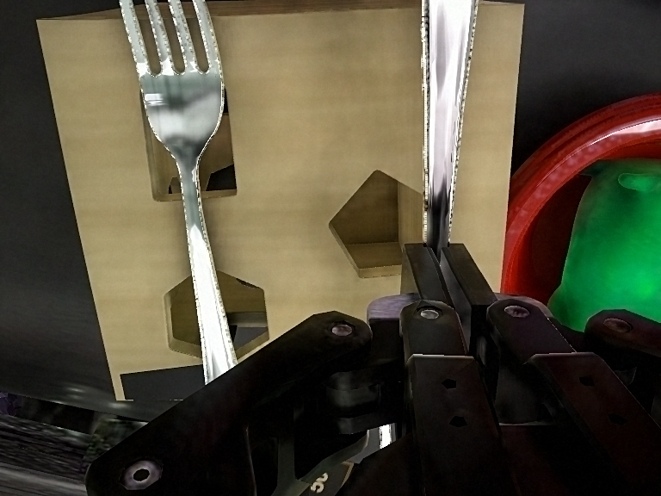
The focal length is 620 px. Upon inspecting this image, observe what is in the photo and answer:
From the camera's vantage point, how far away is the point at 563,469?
0.089 metres

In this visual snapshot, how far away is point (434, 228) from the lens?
161mm

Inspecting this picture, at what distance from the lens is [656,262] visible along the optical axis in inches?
11.15

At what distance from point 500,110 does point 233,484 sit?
0.483 ft

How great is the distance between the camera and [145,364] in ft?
0.752

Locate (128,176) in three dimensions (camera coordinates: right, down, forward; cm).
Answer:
(-6.5, -2.3, 19.9)

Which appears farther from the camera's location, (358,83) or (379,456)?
(358,83)

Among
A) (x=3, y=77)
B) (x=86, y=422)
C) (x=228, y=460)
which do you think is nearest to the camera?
(x=228, y=460)

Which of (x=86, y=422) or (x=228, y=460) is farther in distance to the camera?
(x=86, y=422)

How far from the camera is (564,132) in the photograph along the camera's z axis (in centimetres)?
29.0

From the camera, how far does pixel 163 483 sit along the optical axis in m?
0.083

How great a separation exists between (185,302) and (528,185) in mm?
171

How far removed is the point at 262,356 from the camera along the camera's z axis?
0.365 ft

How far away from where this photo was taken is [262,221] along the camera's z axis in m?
0.206

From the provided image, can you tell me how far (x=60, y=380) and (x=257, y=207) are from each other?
26.7 cm

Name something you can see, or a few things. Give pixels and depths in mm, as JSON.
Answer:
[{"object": "fork", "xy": [186, 108], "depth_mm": 188}, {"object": "red bowl", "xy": [570, 131], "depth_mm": 288}]

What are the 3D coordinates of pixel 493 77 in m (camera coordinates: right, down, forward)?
(0.050, -0.052, 0.188)

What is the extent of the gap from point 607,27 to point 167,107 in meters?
0.240
